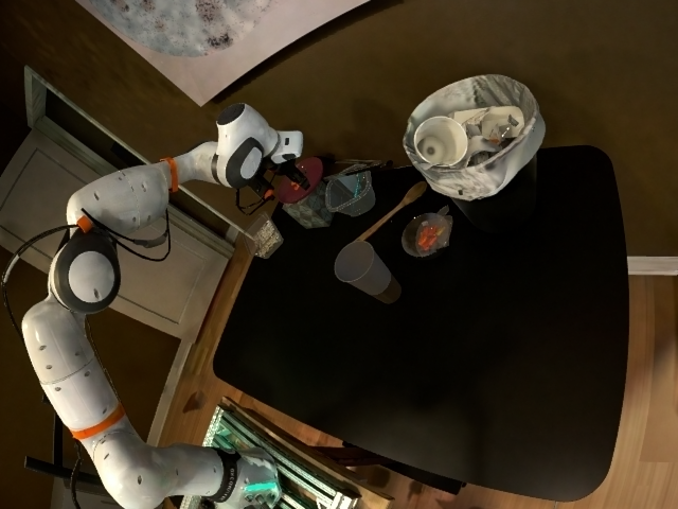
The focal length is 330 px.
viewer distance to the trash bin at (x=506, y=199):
22.4 inches
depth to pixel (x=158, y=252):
91.5 inches
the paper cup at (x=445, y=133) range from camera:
21.5 inches
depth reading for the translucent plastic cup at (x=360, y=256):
29.2 inches
